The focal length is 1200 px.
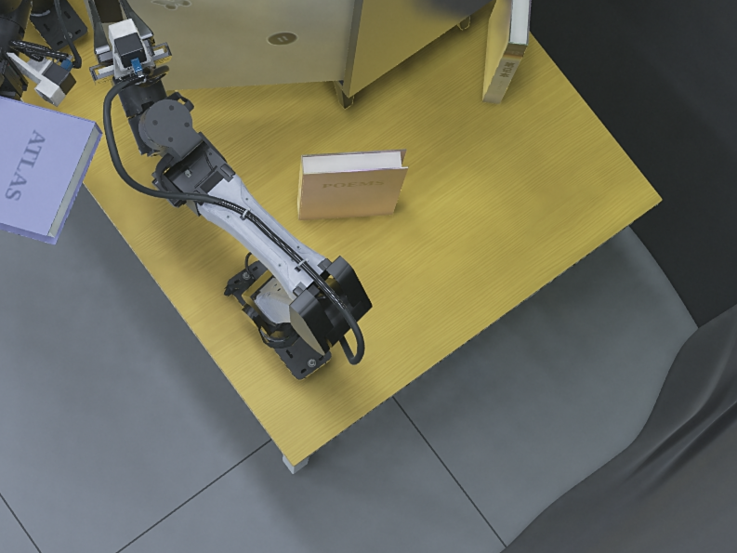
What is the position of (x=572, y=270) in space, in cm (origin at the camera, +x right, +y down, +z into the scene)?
(47.7, -1.3, 278.4)

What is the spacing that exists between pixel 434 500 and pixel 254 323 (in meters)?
0.977

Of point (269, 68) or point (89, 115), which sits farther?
point (89, 115)

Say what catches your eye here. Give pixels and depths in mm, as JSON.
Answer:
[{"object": "pink book", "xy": [351, 195], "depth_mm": 1877}, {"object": "beige book", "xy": [505, 62], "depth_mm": 1901}]

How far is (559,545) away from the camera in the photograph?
81.47 inches

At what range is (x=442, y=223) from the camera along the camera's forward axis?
200.3 centimetres

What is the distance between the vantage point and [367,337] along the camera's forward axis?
1946 millimetres

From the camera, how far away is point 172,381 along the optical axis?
2648mm

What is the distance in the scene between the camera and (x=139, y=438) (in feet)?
8.573

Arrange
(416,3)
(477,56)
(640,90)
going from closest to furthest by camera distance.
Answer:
(416,3) → (477,56) → (640,90)

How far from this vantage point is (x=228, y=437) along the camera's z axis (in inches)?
103.48

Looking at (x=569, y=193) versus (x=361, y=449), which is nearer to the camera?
(x=569, y=193)

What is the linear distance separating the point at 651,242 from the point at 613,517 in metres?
1.014

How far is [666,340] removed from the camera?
276.1 centimetres

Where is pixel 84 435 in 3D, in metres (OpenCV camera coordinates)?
(-0.615, 0.344, 2.605)

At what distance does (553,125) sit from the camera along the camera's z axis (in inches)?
81.18

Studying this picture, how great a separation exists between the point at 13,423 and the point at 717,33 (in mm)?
1645

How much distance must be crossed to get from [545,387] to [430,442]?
293 mm
